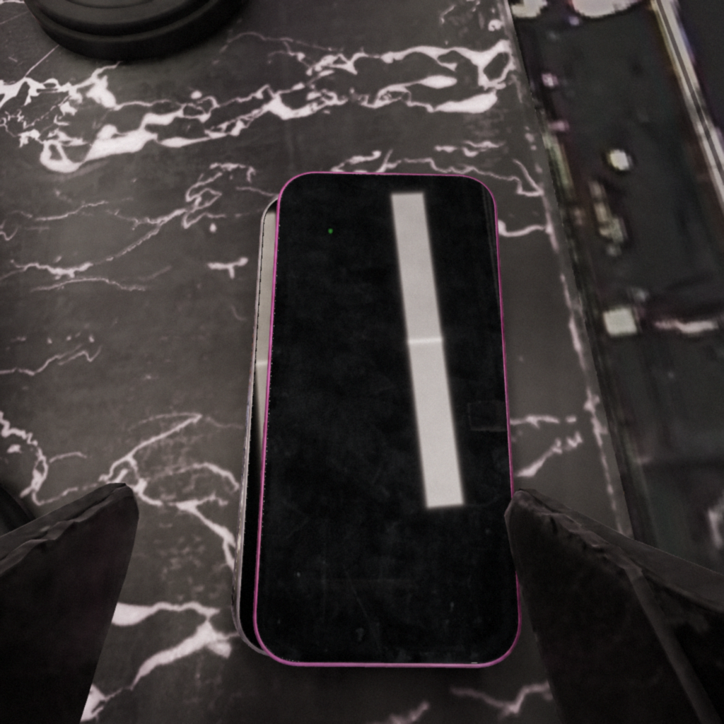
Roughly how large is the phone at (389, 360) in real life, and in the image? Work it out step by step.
Real size ≈ 14.5 cm
Endpoints: (386, 666), (391, 172)
Size in the image = √((391 - 386)² + (666 - 172)²) = 494 px
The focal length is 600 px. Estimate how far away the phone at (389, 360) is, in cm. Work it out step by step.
Distance from the camera = focal length × real size / size in the image = 600 × 14.5 / 494 = 17.6 cm
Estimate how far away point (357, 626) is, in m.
0.156
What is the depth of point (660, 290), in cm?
23.4
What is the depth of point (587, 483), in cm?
20.7
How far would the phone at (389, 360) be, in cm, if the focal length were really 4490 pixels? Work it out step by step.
Distance from the camera = focal length × real size / size in the image = 4490 × 14.5 / 494 = 131.8 cm
